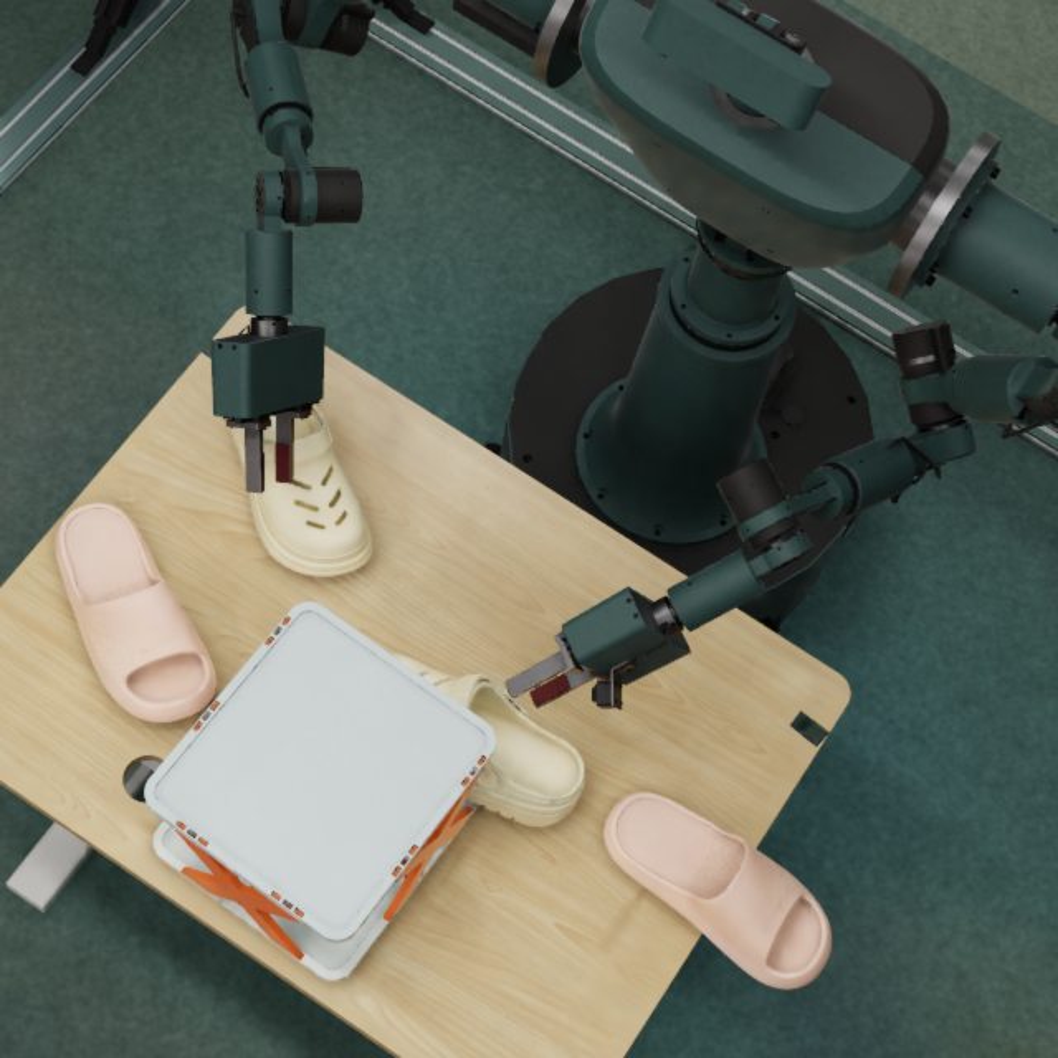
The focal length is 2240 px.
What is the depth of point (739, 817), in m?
2.33
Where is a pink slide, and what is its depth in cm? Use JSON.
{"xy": [762, 939], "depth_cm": 221.8}
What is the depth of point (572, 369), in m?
2.94
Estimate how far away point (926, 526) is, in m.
3.21
